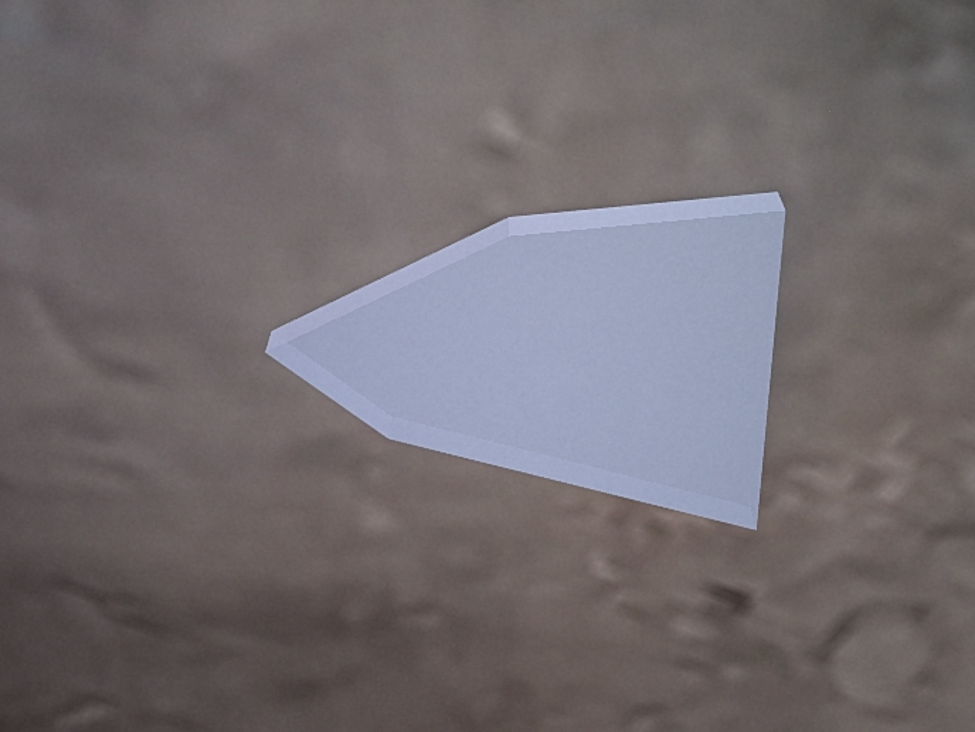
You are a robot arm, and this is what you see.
**Tell me the along-axis distance from the gripper's tips to the small grey shard.**
67 millimeters

**Relative to my fingertips, how far to the side is the small grey shard?**
right: 13 millimeters

**Fingertips to point (102, 453), what's the distance?**
103 millimeters

**tcp to point (26, 461) along the approach axis, how far**
81 millimeters

